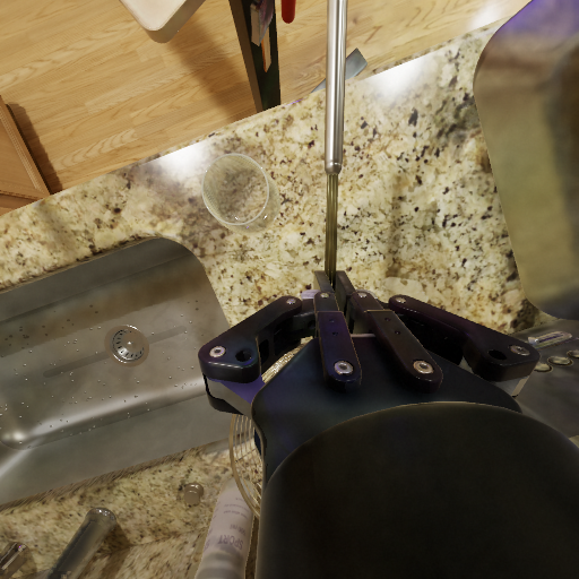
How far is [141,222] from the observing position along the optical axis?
0.348 m

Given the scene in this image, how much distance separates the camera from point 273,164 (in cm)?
33.2

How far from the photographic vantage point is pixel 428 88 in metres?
0.312

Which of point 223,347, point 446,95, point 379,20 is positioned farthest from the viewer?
point 379,20

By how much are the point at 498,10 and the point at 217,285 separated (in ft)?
5.677

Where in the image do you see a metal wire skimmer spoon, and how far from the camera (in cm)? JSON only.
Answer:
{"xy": [333, 128], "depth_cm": 14.4}

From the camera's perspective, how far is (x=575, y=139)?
6.94 inches

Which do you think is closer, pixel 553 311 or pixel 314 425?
pixel 314 425

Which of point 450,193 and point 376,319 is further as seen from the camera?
point 450,193

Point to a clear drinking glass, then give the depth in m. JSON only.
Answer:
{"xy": [233, 190], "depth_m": 0.329}

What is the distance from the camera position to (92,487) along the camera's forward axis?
0.441 metres

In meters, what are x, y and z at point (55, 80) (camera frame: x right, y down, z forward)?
(-1.093, -0.977, 1.110)

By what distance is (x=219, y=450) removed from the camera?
423mm

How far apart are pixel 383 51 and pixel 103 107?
4.371 feet

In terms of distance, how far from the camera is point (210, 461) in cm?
42.5

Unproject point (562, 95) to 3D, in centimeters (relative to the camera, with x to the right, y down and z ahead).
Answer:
(19.8, -14.1, 17.2)

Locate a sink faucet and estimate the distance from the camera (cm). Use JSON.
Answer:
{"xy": [91, 526], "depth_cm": 42.0}

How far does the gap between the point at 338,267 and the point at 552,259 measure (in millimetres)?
219

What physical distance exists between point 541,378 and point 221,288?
16.47 inches

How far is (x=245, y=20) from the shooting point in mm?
432
